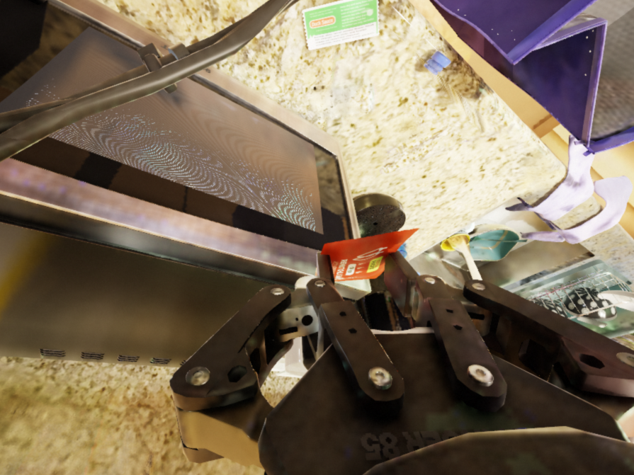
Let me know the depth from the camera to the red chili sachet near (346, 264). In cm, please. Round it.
about 17 centimetres
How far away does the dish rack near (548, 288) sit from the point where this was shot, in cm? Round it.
about 105 centimetres
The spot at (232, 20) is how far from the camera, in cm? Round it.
about 33 centimetres
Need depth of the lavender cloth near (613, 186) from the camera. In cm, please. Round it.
about 71 centimetres
